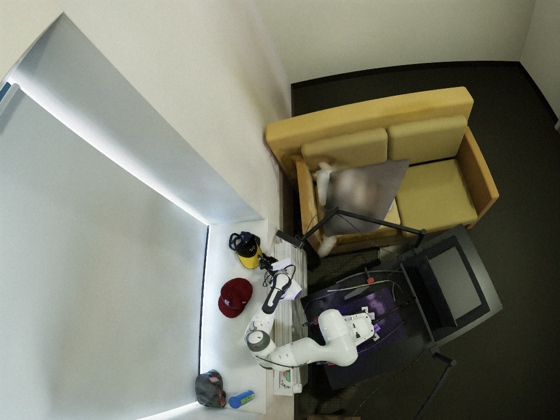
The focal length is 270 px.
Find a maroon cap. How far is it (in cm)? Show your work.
Location: (227, 303)
Edges: (220, 288), (246, 304)
Size in the image = sqrt((246 - 220)^2 + (304 - 288)^2) = 31 px
Physical size: about 18.1 cm
Distance from the camera = focal length * physical size / size in the image = 270 * 18.1 / 31 = 157.6 cm
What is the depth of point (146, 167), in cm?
119.0
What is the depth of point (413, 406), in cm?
158.4
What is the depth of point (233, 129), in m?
1.45
